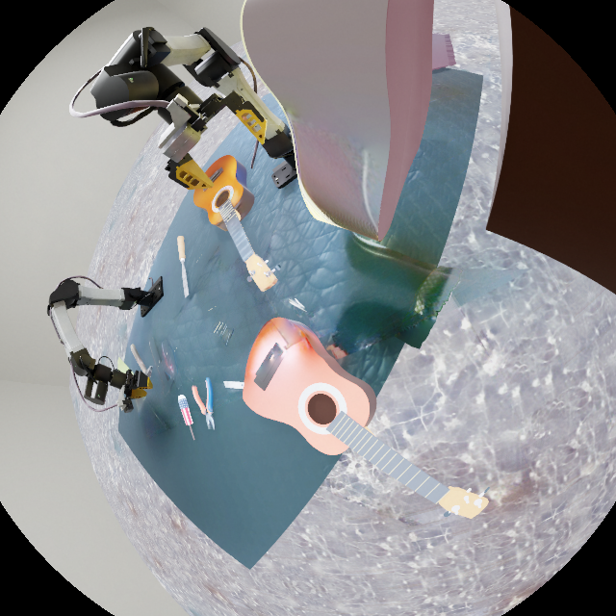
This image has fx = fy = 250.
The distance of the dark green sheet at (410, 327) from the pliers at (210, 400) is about fifty-six centimetres.
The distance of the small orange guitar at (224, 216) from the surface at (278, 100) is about fifty-two centimetres.
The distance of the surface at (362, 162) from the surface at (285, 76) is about thirteen centimetres.
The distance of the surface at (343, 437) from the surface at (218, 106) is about fifty-four centimetres.
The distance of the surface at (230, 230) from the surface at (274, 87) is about fifty centimetres.
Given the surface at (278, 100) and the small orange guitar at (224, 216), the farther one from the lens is the small orange guitar at (224, 216).
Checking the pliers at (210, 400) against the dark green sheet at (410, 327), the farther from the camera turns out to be the pliers.
